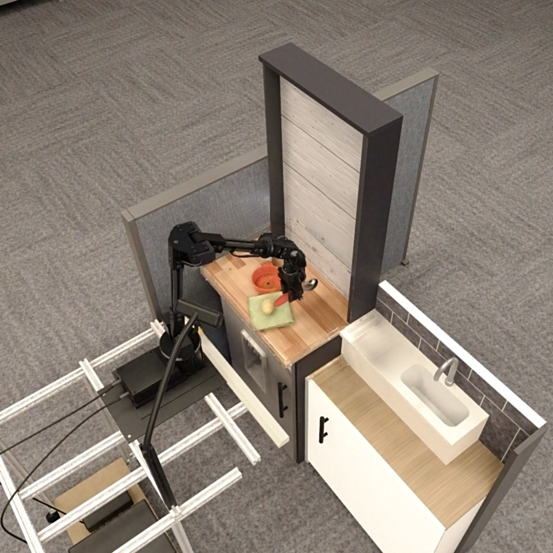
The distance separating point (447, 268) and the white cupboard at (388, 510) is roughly 1.2 m.
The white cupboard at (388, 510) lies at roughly 1.5 m from the camera.
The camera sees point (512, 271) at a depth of 2.4 m.
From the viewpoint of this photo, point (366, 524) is 1.7 m away.
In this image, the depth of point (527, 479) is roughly 1.9 m.
